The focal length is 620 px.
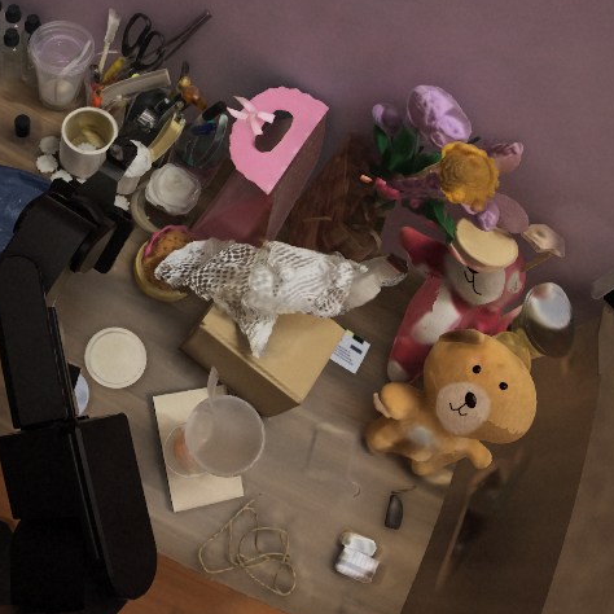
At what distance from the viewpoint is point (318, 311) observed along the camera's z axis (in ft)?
2.293

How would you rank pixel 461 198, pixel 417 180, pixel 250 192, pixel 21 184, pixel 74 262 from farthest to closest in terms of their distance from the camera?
1. pixel 21 184
2. pixel 250 192
3. pixel 417 180
4. pixel 461 198
5. pixel 74 262

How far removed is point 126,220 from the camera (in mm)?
626

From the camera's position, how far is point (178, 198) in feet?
2.661

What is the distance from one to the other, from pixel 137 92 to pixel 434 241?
17.57 inches

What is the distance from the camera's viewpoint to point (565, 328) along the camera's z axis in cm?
86.4

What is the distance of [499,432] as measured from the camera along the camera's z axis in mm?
754

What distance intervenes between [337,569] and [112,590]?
0.402 m

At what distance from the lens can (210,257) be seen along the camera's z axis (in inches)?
31.46

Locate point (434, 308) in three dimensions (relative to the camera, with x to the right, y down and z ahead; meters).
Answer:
(0.173, 0.004, 0.832)

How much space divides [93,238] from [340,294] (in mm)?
285

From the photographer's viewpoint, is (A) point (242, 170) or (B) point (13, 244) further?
(A) point (242, 170)

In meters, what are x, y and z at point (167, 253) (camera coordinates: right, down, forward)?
(-0.186, -0.072, 0.816)

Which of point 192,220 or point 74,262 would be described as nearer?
point 74,262

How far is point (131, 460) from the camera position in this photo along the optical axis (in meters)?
0.530

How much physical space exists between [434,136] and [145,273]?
0.412m

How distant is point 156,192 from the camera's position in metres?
0.806

